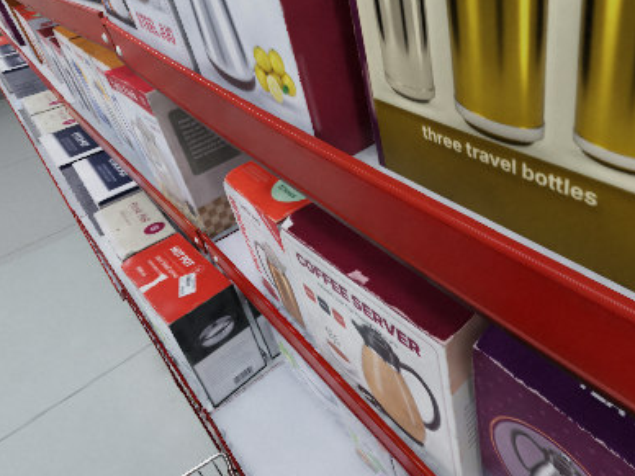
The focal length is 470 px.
Q: Where along the depth axis is the hot pot box seen at (169, 273), counting from the camera? (in centimeters) Just the number.
A: 93.1
Q: Which lies at a shorter distance from the camera: the surface at (398, 368) or the water jug box seen at (82, 46)?
A: surface at (398, 368)
Q: For this image, determine the depth of the surface at (534, 54). (in centimeters) Just the number.
A: 13.9
Q: How far from the hot pot box seen at (169, 273) is the water jug box seen at (82, 46)? (in centimeters) Just the number.
A: 44.4
Q: Looking at this photo, would you say the surface at (344, 185) is nearer to the camera than the surface at (157, 231)? Write 1 for yes and 0 for no.
A: 1
Q: How much distance separates the camera from the surface at (403, 241)? (in centimeters) Just the number.
A: 22.4
Q: Checking: how far is the surface at (177, 221) from my camera right now? (in centimeters) Just the number.
A: 88.3
